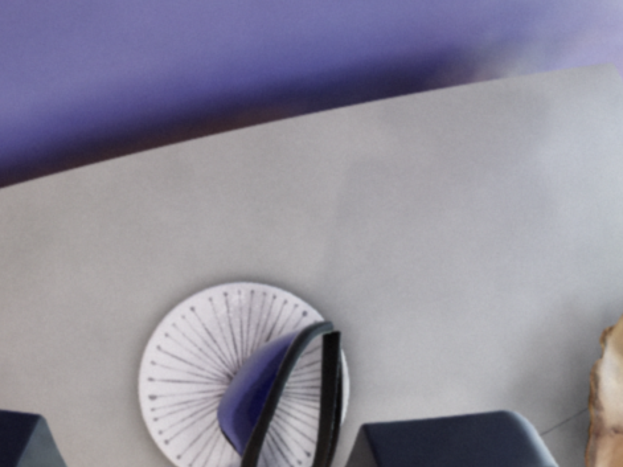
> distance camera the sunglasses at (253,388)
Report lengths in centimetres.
approx. 22.0 cm
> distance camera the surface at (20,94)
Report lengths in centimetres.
approx. 22.6 cm
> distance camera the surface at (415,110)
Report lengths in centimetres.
approx. 31.3 cm
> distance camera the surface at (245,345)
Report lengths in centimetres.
approx. 24.9 cm
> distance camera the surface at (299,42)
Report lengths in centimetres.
approx. 28.1 cm
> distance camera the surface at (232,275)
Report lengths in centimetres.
approx. 26.5 cm
